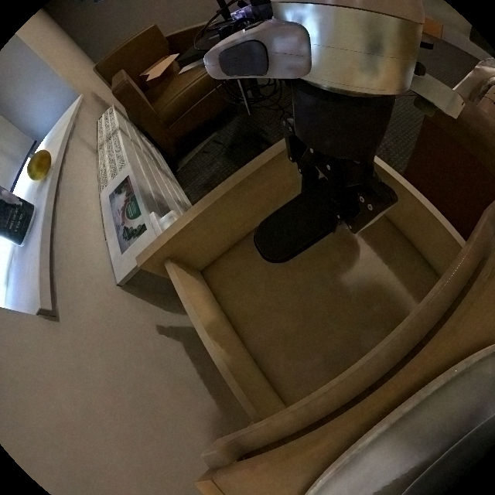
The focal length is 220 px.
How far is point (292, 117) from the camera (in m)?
0.193
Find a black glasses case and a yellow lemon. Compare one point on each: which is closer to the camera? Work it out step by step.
Black glasses case: at (315, 214), depth ≈ 23.7 cm
Yellow lemon: at (39, 171), depth ≈ 29.6 cm
Compare the depths: 23.7 < 29.6
Closer to the camera: black glasses case
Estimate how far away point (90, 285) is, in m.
0.297
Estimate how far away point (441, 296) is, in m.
0.123
